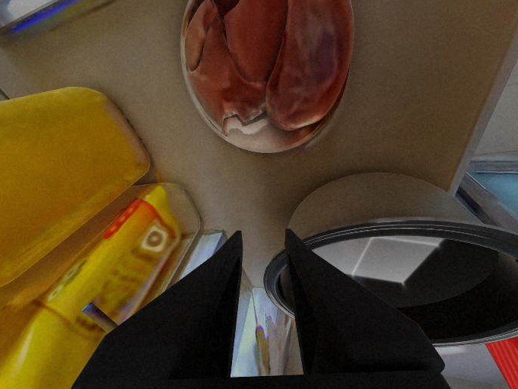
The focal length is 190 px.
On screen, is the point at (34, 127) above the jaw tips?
yes
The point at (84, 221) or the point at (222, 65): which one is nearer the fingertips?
point at (222, 65)
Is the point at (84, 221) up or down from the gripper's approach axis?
down
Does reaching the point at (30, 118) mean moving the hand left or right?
left
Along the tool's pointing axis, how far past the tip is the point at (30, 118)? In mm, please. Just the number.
87
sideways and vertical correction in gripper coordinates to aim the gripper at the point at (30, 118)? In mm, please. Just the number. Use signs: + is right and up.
-203, 61
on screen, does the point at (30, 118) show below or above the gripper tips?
above
